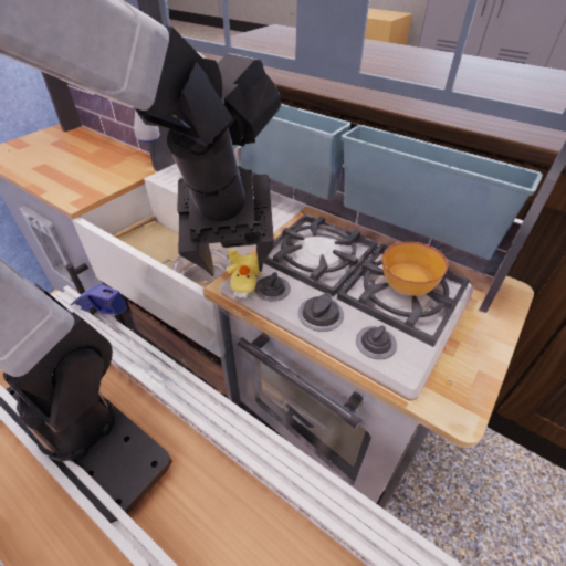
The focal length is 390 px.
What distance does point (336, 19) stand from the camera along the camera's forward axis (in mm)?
500

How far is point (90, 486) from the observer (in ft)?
1.121

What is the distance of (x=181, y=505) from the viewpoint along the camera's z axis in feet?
1.147

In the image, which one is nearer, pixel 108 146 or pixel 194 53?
pixel 194 53

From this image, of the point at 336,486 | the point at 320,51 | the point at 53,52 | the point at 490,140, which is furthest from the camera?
the point at 490,140

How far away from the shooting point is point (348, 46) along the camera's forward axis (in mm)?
511

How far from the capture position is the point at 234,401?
30.96 inches

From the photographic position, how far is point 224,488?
36.1 cm

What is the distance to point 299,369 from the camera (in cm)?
55.4

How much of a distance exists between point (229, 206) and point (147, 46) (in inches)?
7.18

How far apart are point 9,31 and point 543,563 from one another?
109.4 centimetres

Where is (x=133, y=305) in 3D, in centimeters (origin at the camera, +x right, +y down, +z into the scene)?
(-33.0, 5.0, 84.9)

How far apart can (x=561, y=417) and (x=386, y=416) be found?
592 millimetres

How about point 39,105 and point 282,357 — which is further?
point 39,105

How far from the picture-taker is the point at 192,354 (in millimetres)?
794

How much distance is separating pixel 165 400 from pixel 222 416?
6.5cm

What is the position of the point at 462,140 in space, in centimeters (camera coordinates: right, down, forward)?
(28.5, -22.5, 61.2)
